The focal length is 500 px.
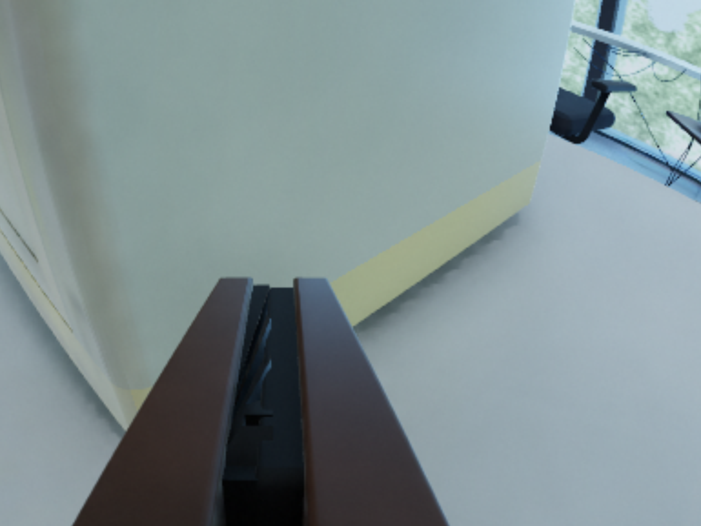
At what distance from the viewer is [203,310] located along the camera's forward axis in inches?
1.98

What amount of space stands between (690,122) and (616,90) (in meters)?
0.284

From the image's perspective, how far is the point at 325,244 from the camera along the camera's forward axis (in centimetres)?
11.2

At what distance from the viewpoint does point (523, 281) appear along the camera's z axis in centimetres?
18.3

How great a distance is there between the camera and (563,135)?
139.6cm

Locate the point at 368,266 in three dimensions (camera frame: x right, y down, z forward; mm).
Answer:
(5, 1, 131)

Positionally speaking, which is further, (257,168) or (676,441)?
(676,441)

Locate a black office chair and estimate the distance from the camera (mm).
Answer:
[568, 115], 1375 mm

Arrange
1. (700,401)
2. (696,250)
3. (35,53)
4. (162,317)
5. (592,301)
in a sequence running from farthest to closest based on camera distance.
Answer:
(696,250)
(592,301)
(700,401)
(162,317)
(35,53)

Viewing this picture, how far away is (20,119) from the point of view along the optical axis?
0.061 metres

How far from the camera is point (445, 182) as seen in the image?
14.3 cm

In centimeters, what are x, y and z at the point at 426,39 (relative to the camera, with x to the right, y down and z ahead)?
(1.8, -5.1, 10.6)

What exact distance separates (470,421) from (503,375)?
22 mm

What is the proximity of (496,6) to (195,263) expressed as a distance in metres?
0.104

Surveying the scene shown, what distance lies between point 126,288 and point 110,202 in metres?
0.016

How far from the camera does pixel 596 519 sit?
0.105m

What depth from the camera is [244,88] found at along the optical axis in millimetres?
76

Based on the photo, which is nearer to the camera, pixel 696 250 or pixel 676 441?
pixel 676 441
